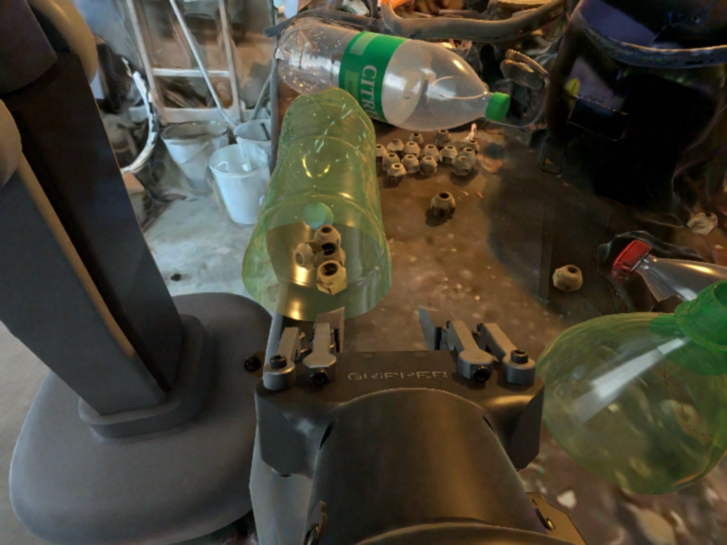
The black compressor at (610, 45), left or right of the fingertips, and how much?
Roughly 9 inches right.
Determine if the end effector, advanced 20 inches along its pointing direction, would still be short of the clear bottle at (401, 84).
nope
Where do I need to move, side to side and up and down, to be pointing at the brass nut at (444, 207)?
I'd say 3 inches right and 2 inches up.
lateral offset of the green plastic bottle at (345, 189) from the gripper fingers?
Estimate: 1 inch left.
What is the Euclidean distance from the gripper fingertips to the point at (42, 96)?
The gap is 15 inches.
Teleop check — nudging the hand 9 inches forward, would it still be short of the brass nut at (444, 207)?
nope
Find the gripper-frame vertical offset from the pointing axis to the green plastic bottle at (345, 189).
Shift 3 inches up.
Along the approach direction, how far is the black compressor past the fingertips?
Approx. 6 inches.
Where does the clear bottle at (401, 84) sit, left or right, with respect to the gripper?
Easy: right.
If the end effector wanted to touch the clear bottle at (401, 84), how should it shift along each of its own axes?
You'd move 1 inch right, 8 inches up and 10 inches forward.
